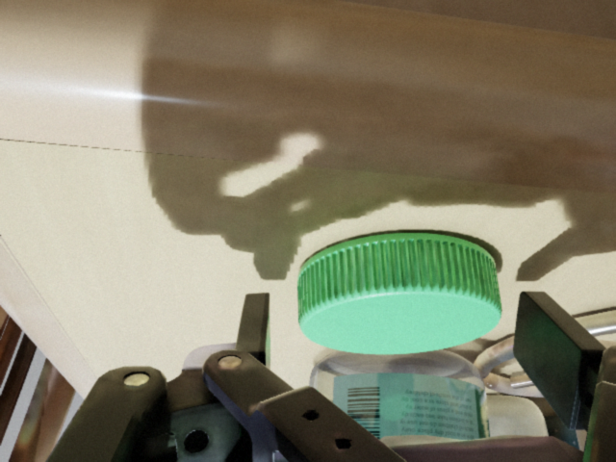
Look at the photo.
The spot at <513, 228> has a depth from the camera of 5.9 in.
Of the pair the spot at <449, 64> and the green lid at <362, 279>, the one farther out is the green lid at <362, 279>.
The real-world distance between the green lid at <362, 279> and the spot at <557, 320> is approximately 2.0 in.
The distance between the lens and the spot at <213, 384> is 4.4 in.
